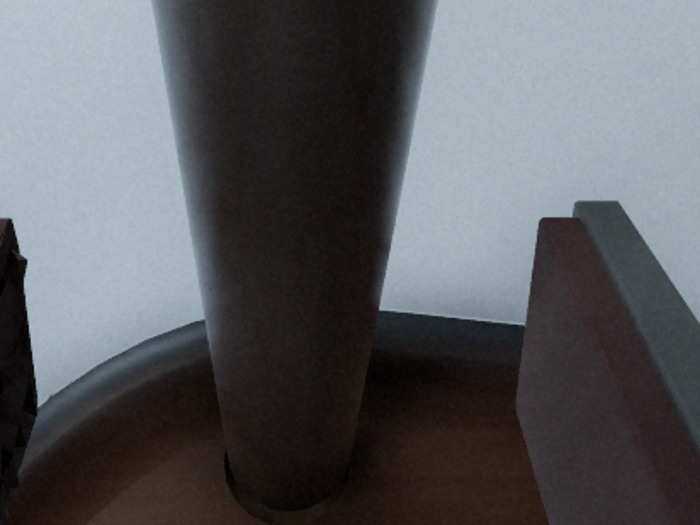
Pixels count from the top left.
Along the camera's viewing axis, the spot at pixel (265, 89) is 2.0 in out.
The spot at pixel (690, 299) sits 5.9 in from the camera.
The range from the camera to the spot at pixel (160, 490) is 5.0 in.
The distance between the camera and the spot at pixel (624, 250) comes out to 3.1 in.
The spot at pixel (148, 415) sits 5.0 in from the camera.
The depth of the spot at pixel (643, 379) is 2.6 in.
